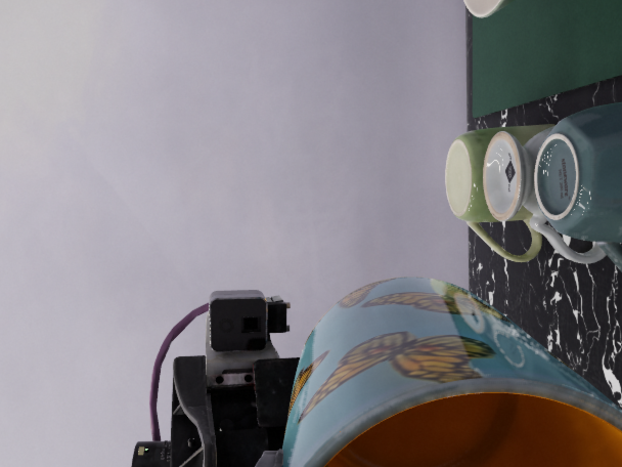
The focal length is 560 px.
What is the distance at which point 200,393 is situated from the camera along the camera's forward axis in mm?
341

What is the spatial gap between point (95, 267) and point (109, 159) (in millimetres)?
151

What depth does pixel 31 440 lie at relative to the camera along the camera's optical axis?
79.4 centimetres

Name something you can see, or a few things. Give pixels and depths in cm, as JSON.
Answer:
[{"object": "grey mug", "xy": [611, 181], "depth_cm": 29.1}]

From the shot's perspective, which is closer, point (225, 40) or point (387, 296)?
point (387, 296)

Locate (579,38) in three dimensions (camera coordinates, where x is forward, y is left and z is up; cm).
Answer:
(49.1, -22.2, 16.0)

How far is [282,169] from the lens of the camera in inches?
31.23

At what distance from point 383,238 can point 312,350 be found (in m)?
0.651

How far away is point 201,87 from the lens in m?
0.774

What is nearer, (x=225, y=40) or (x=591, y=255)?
(x=591, y=255)

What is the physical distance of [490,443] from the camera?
207 millimetres

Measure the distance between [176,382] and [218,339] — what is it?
59 mm

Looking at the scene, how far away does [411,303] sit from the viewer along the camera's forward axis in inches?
6.28

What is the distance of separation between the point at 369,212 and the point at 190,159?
0.851ft

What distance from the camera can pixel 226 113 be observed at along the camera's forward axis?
0.780 meters

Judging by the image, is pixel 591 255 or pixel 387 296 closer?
pixel 387 296

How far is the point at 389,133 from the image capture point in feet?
2.633

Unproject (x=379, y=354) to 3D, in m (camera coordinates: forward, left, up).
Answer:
(0.125, -0.015, -0.027)
